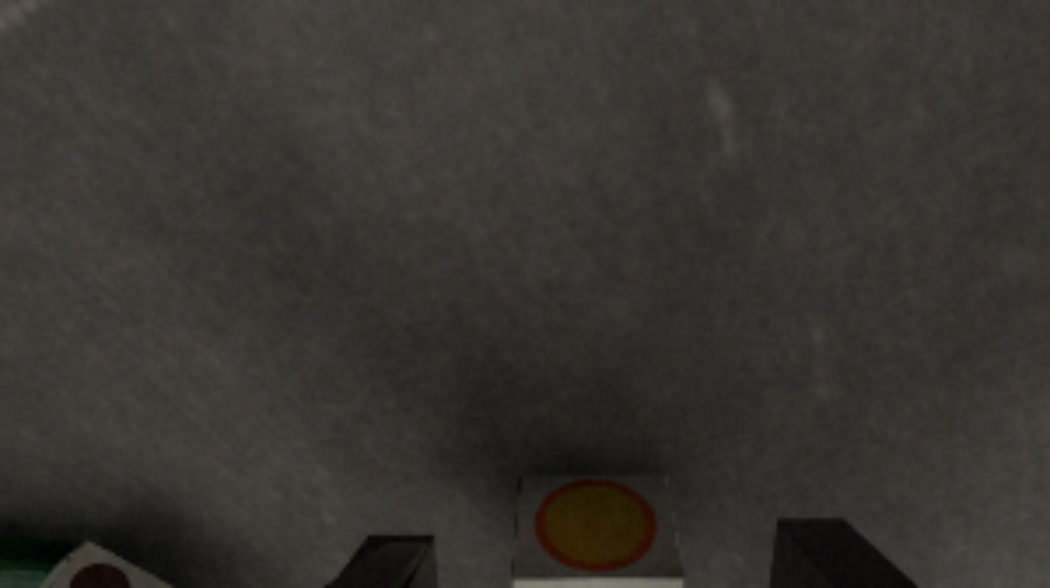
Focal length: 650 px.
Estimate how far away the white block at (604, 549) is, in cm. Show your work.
Real size ~ 2.9 cm
Endpoints: (515, 549), (678, 549)
Size in the image = 678 - 515 = 163 px
Depth = focal length * real size / size in the image = 650 * 2.9 / 163 = 11.6 cm
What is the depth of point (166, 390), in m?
0.121
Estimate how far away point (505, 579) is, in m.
0.153
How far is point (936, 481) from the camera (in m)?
0.134
